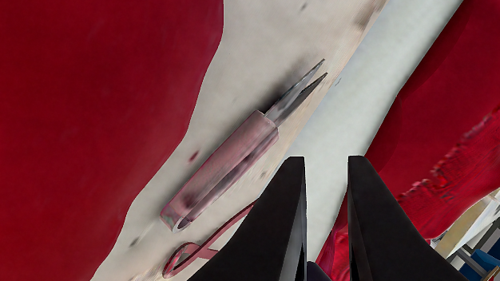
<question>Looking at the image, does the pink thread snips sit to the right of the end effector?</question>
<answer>No</answer>
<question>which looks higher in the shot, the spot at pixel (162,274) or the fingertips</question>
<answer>The fingertips</answer>
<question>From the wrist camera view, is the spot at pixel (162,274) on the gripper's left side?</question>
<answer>Yes</answer>
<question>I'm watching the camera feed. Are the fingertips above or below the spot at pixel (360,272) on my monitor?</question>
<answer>Above</answer>
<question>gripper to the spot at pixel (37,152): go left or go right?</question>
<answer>left</answer>
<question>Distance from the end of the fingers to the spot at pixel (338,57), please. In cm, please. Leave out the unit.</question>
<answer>22.0</answer>
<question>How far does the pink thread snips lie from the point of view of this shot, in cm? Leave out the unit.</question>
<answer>29.1</answer>
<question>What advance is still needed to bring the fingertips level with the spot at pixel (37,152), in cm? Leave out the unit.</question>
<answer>4.1</answer>
